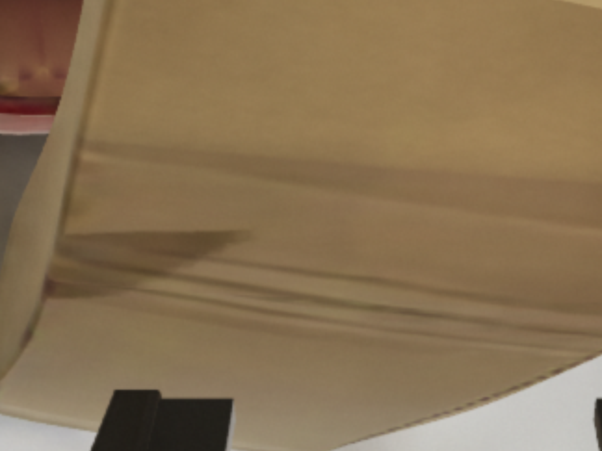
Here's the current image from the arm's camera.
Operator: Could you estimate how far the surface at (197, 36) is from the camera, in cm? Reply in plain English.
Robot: Estimated at 12.2cm.
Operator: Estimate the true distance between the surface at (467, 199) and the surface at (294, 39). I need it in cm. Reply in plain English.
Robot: Roughly 4.6cm in a straight line.
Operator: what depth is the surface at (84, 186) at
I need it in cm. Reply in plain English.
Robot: About 16.3cm.
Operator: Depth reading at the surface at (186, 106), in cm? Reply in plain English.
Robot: Roughly 13.8cm from the viewpoint.
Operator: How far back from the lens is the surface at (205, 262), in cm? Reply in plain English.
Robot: Roughly 18.9cm.
